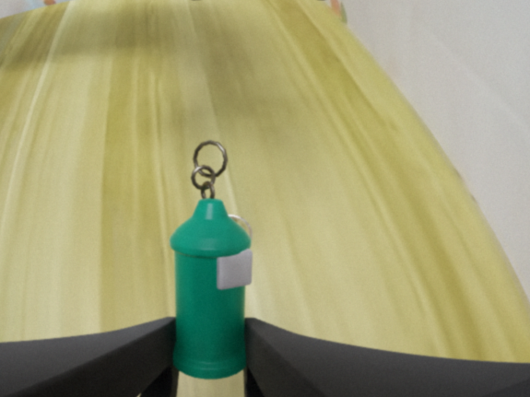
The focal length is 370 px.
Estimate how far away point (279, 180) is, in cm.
25.0
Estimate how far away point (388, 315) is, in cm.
18.3
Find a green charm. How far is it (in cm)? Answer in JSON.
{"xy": [202, 267], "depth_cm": 7.1}
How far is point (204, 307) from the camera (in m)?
0.07
